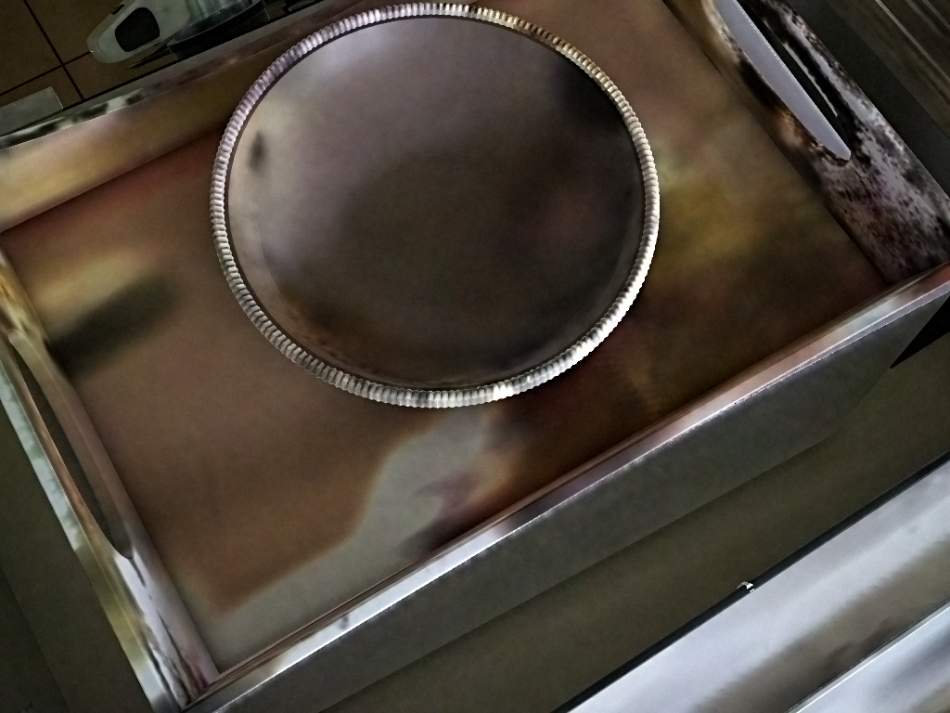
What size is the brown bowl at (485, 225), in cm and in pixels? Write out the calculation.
Physical span ≈ 25.1 cm
Edges: (209, 205), (659, 205)
Apparent span = 659 − 209 = 450 px
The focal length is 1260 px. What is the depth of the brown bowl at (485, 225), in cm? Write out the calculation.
Distance = focal length × physical span / apparent span = 1260 × 25.1 / 450 = 70.3 cm
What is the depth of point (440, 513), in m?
0.698
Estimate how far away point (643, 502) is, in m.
0.857
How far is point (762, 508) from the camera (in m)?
1.021
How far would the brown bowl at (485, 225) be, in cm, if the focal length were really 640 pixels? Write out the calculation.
Distance = focal length × physical span / apparent span = 640 × 25.1 / 450 = 35.7 cm
